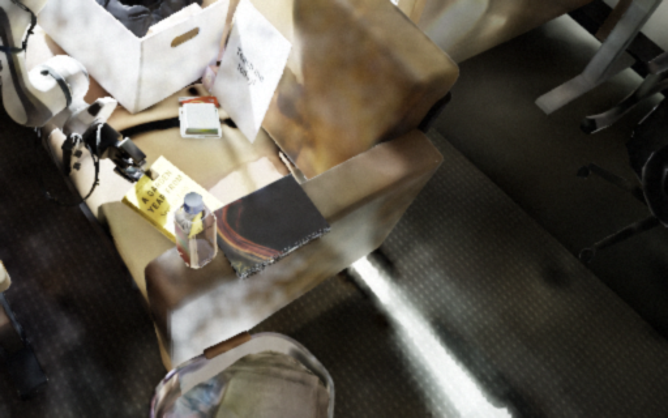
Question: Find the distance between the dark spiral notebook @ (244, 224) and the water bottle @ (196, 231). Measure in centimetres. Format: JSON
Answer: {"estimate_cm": 18}

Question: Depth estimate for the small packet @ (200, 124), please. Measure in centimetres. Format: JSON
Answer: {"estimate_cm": 154}

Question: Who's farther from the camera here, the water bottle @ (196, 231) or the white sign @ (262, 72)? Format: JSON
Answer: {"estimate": "white sign"}

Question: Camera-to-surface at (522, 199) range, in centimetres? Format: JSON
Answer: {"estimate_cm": 229}

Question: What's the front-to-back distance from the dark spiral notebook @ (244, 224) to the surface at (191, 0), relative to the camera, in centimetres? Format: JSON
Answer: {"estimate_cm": 40}

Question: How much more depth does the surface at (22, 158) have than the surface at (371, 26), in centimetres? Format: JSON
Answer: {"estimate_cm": 63}

